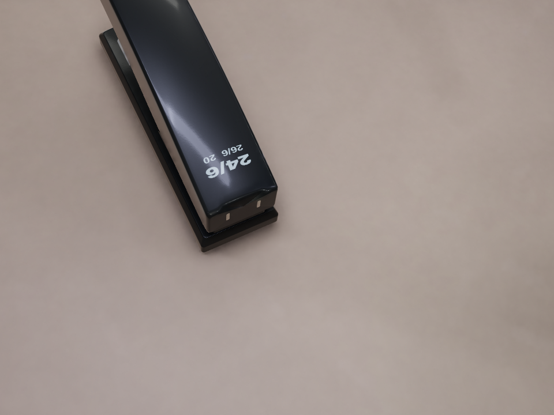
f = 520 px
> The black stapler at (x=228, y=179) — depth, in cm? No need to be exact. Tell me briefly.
Estimated at 18cm.
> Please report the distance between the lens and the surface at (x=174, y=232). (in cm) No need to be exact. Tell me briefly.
Maybe 21cm.
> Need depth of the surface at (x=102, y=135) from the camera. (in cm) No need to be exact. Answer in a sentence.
It's 22cm away.
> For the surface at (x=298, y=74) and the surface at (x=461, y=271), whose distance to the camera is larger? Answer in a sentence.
The surface at (x=298, y=74) is farther.
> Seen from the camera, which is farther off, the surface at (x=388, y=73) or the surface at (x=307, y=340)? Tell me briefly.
The surface at (x=388, y=73), I'd say.
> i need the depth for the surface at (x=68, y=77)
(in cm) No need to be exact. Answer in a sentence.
It's roughly 24cm from the lens.
